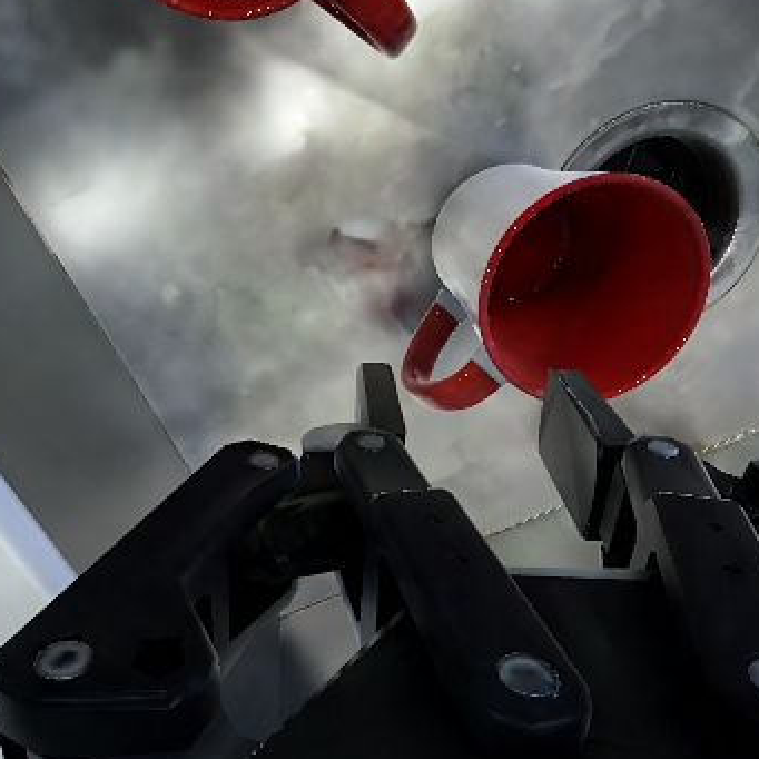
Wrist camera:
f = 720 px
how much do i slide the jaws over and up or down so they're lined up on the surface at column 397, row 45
Left 0.6 centimetres and up 7.8 centimetres
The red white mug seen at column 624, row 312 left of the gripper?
Nope
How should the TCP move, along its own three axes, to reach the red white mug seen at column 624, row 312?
Right 9.7 centimetres, down 2.6 centimetres and forward 14.5 centimetres
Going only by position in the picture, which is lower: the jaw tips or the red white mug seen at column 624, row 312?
The jaw tips
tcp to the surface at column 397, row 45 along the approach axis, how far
13.3 centimetres
